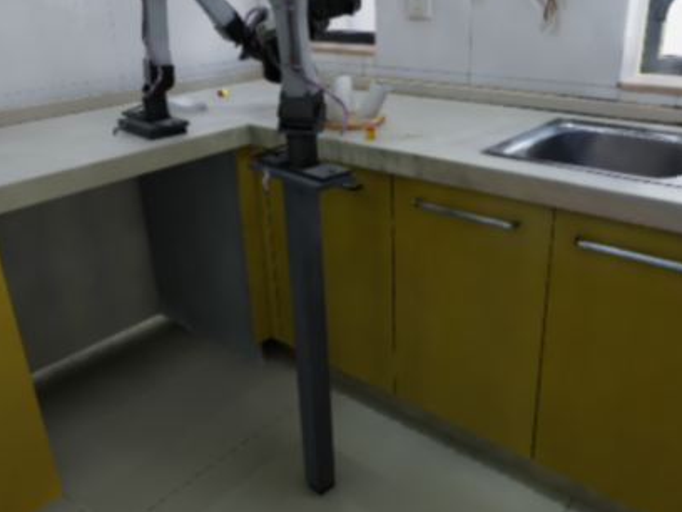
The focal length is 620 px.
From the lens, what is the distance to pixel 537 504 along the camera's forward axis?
1.49 metres

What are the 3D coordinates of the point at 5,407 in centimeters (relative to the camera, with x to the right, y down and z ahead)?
(-73.9, 33.3, 143.7)

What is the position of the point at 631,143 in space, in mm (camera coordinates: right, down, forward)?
(717, -279, 1499)

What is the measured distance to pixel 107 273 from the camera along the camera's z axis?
2.20 metres

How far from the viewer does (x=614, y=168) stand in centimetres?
154.5

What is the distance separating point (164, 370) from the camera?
2067 millimetres

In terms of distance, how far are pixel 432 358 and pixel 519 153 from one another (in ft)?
1.83

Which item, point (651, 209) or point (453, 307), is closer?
point (651, 209)

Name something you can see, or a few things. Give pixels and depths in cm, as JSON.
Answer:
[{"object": "yellow cabinet door", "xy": [460, 278], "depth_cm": 143.7}, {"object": "hanging cord", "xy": [549, 4], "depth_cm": 162.3}]

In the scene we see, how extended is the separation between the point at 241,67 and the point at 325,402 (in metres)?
1.46

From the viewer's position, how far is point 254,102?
1999mm

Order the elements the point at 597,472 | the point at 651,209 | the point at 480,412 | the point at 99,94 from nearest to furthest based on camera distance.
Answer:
the point at 651,209 < the point at 597,472 < the point at 480,412 < the point at 99,94

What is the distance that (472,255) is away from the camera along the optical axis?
54.80 inches

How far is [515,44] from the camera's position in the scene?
174.3 centimetres

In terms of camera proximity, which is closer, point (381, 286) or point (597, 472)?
point (597, 472)

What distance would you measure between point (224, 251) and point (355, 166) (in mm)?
626

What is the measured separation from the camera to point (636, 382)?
1.23m

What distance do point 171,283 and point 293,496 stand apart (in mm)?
993
